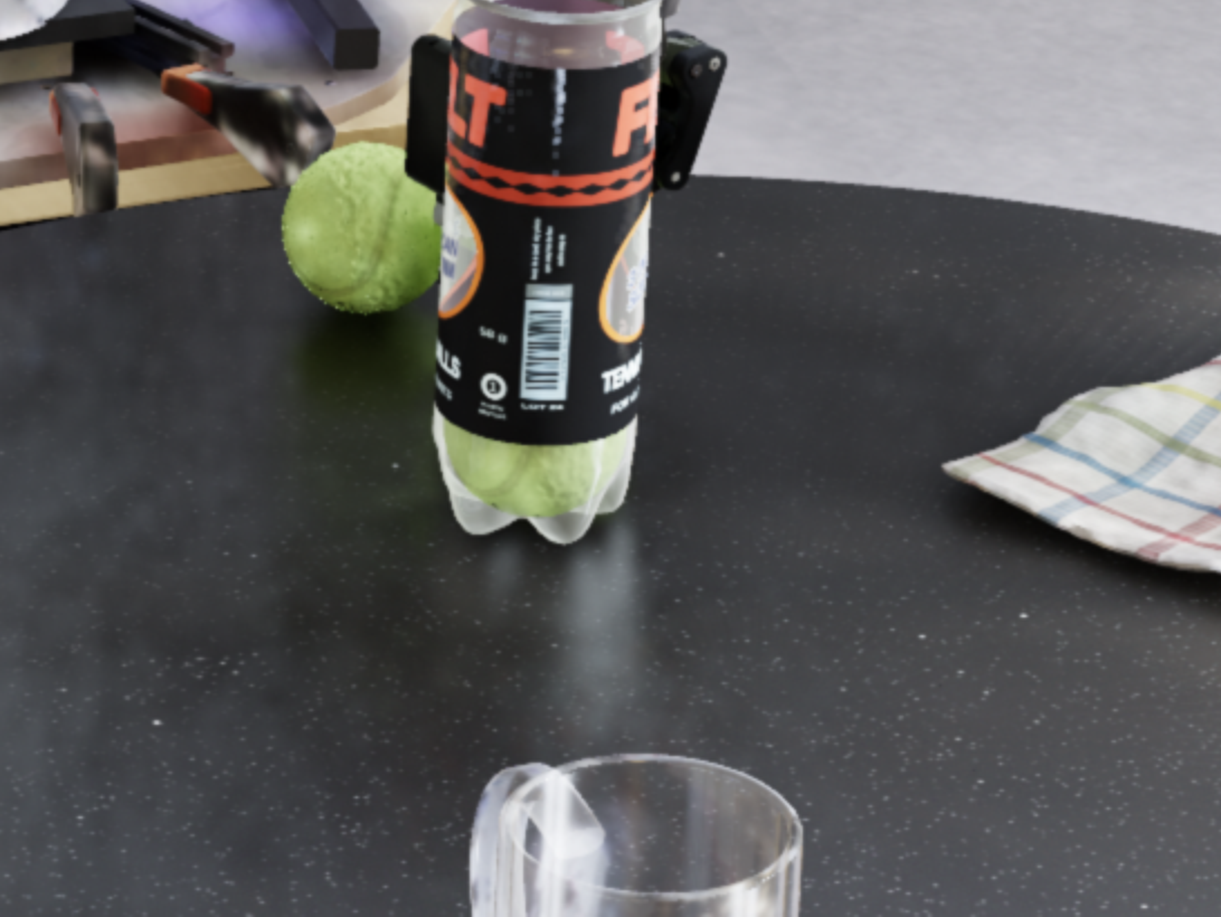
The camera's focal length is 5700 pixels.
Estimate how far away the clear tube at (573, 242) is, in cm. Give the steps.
Actual size ~ 7.4 cm
Opposite edges: (443, 237), (648, 246)
Apparent size = sqrt((648 - 443)**2 + (246 - 237)**2) = 205 px
Distance = focal length * actual size / apparent size = 5700 * 7.4 / 205 = 205.8 cm
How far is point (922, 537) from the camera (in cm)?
213.1
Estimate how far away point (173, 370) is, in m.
2.232
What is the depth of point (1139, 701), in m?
2.017
